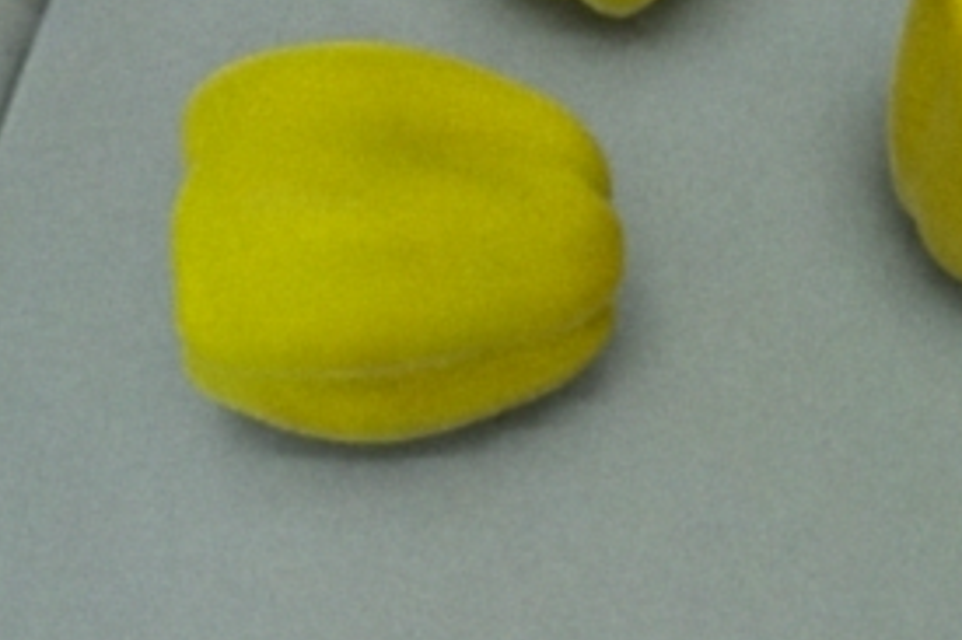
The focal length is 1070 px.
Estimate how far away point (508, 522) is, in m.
0.218
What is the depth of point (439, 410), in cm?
20.8
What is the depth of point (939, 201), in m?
0.210
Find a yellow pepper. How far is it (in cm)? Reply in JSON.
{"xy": [348, 169], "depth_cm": 18.2}
